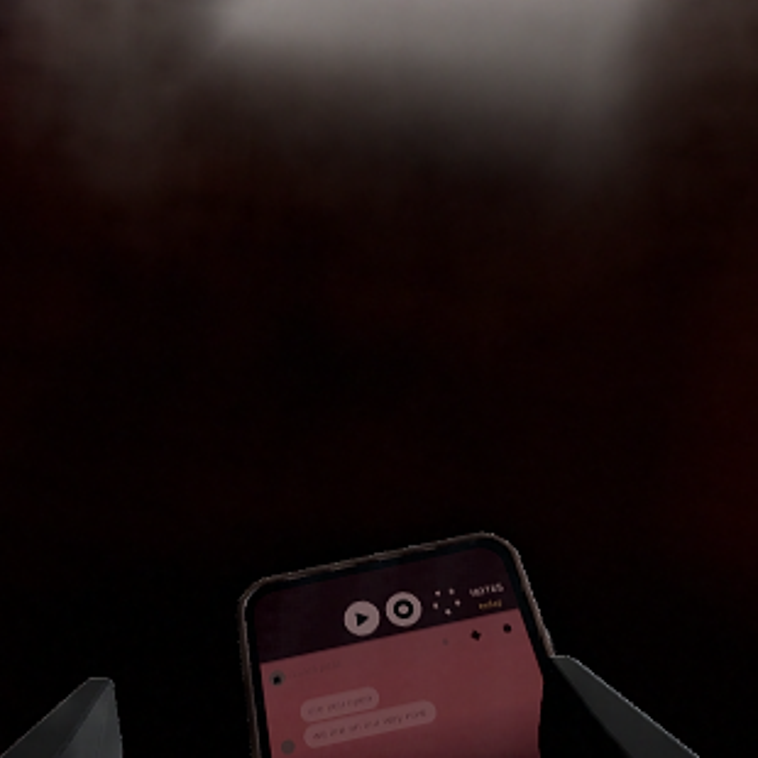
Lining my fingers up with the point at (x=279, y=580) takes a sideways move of 12 mm to the left.
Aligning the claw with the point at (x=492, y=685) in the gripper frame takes 40 mm to the right and 70 mm down.
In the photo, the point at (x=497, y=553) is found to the right of the gripper.
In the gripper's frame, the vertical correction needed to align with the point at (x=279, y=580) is 62 mm down.
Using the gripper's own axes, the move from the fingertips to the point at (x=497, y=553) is 46 mm to the right, 54 mm down and 111 mm forward.
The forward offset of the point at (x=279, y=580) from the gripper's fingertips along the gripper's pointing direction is 110 mm.
